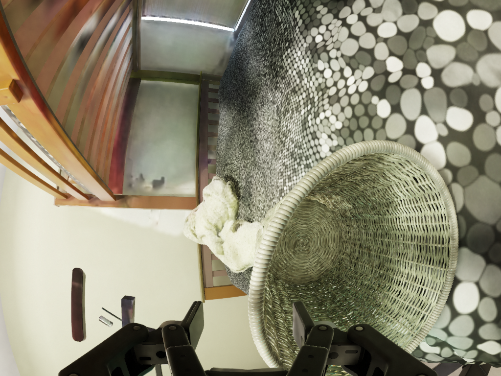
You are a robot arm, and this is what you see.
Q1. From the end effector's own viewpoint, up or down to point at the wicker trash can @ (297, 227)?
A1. up

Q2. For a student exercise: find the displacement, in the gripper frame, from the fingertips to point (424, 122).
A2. 26.3 cm to the right; 19.5 cm up; 9.3 cm forward

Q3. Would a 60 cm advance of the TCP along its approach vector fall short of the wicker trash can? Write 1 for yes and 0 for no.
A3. 0

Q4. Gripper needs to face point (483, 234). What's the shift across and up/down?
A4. 28.8 cm to the right; 3.3 cm up

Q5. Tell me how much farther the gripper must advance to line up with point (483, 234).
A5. 1.3 cm

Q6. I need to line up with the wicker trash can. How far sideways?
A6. 9.7 cm to the right

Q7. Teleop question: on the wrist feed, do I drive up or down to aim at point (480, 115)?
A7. up

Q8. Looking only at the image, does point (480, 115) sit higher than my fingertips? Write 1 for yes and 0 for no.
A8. 1

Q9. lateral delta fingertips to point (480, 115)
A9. 30.5 cm to the right

